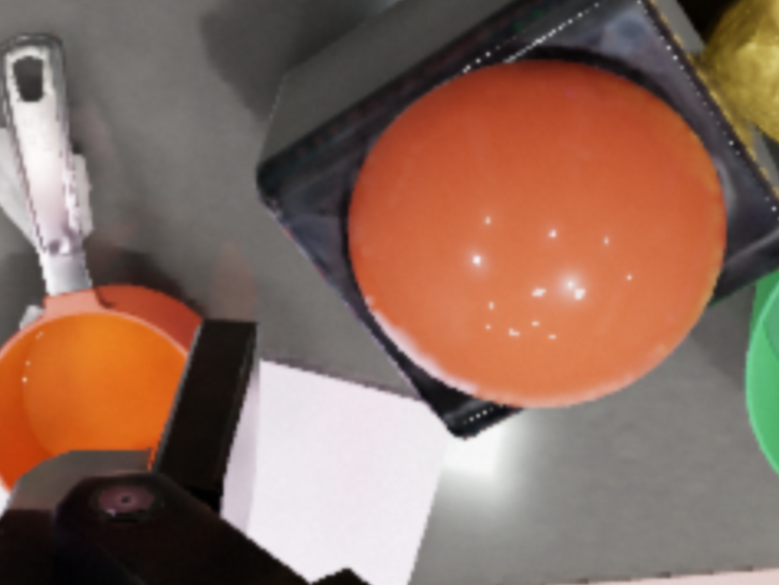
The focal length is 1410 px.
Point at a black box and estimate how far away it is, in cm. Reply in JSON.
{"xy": [520, 136], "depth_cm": 30.5}
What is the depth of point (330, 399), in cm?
45.5
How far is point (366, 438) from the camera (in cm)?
46.2
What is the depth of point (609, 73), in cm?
31.7
